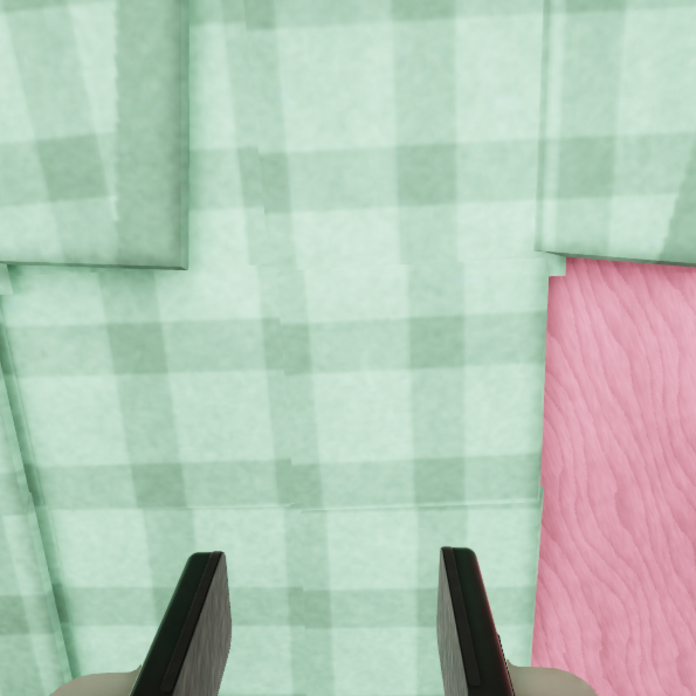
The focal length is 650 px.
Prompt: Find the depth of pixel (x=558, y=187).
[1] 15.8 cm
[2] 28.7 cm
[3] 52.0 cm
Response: [1]

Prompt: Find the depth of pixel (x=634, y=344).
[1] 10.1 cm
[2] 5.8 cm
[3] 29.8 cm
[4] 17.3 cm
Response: [4]

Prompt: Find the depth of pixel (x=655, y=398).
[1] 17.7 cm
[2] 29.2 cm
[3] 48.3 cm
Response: [1]

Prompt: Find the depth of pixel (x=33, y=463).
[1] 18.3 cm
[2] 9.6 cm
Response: [1]

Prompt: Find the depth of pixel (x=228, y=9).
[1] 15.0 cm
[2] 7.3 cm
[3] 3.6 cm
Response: [1]

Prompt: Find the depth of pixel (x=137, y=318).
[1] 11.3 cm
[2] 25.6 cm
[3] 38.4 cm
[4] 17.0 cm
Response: [4]

